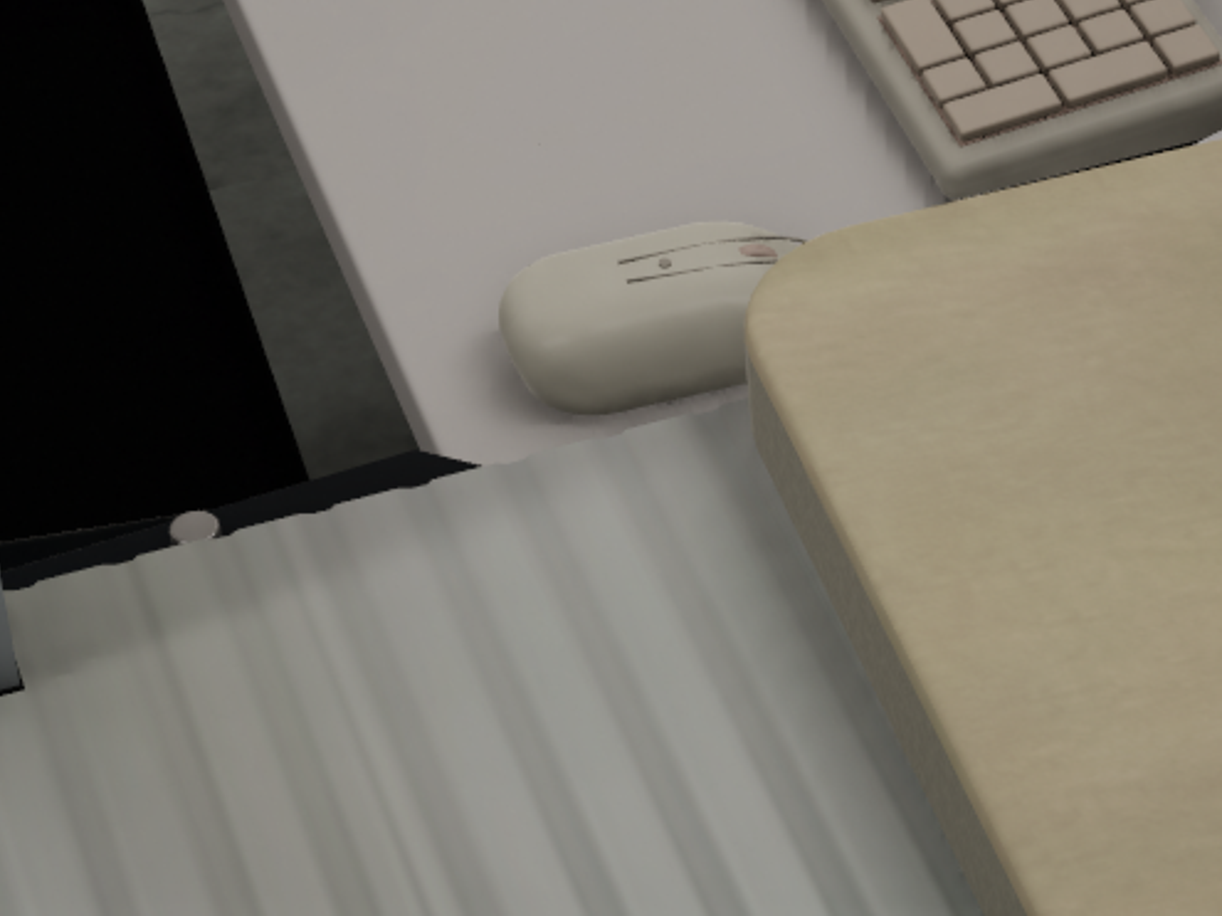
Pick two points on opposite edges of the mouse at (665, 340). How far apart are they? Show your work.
True size: about 5.8 cm
Endpoints: (642, 234), (678, 399)
Size in the image = sqrt((678 - 642)^2 + (399 - 234)^2) = 169 px
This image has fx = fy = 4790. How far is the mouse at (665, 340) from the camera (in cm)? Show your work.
Distance from the camera = focal length * true size / size in the image = 4790 * 5.8 / 169 = 164.4 cm
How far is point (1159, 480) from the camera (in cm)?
131.5
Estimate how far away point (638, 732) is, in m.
1.319
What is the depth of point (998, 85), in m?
1.649
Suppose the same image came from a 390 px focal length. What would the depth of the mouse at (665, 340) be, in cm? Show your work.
Distance from the camera = focal length * true size / size in the image = 390 * 5.8 / 169 = 13.4 cm
